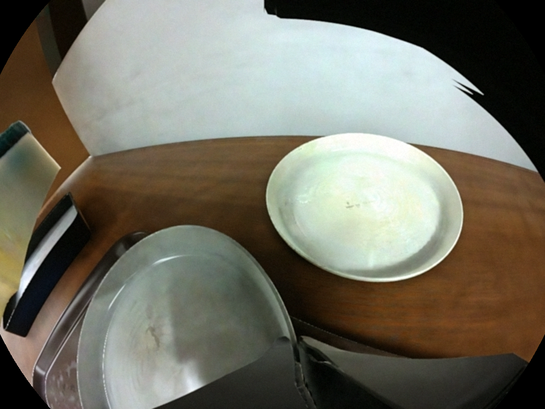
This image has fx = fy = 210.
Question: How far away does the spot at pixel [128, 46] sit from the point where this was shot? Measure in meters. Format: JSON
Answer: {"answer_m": 0.237}

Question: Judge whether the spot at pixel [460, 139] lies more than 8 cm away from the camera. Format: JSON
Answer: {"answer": true}

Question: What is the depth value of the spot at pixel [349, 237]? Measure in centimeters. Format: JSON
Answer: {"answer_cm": 15.7}

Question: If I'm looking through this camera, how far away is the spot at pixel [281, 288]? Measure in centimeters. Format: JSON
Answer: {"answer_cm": 14.4}

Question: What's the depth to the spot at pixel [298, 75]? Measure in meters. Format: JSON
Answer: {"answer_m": 0.230}

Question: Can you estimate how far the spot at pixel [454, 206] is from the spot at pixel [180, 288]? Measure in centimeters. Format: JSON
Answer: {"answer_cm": 23.2}

